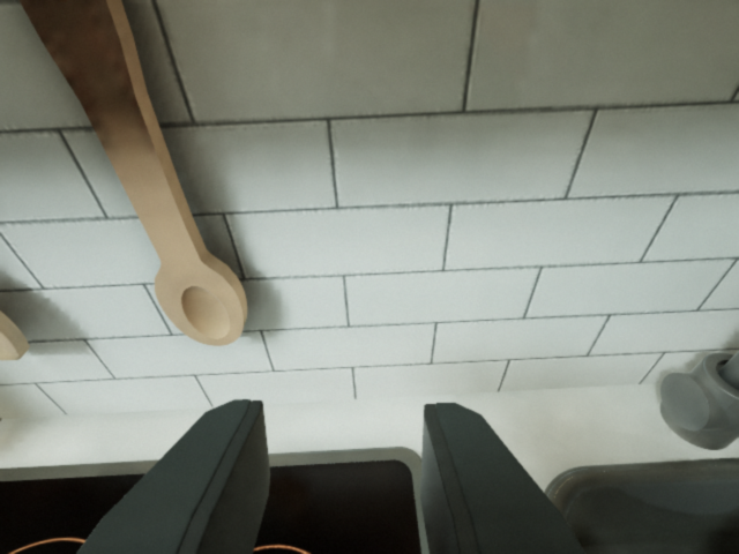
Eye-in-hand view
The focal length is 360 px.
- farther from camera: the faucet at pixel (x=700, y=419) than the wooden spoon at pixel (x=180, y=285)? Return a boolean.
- true
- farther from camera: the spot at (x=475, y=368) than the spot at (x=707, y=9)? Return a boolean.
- true
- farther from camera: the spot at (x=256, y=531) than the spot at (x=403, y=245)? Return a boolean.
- false
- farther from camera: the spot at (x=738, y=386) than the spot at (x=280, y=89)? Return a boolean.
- true
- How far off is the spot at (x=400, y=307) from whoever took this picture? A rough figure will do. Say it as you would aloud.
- twenty centimetres
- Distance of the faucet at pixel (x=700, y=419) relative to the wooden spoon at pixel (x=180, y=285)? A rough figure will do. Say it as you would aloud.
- twenty-eight centimetres
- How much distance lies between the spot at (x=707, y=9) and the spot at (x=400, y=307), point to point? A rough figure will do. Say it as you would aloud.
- sixteen centimetres
